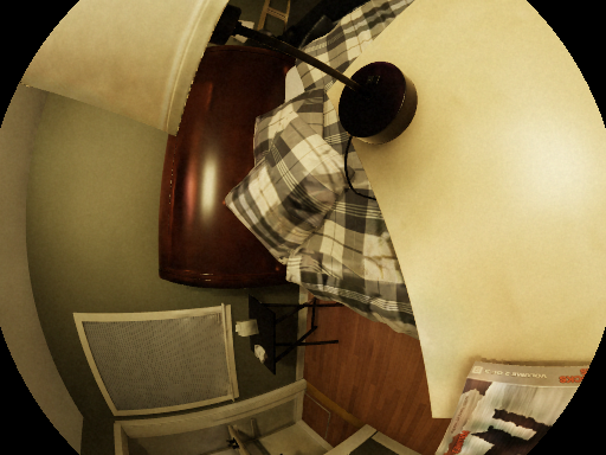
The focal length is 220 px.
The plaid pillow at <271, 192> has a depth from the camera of 95 centimeters.
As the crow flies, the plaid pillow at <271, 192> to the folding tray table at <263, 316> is 92 centimeters.
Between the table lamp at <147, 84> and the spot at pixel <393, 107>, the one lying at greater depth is the spot at pixel <393, 107>.
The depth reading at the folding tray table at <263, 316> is 143 centimeters.
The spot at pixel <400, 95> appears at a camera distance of 21 centimeters.
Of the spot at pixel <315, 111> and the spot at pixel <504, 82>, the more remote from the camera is the spot at pixel <315, 111>.
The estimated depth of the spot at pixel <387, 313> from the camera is 66 centimeters.
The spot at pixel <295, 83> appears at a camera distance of 118 centimeters.
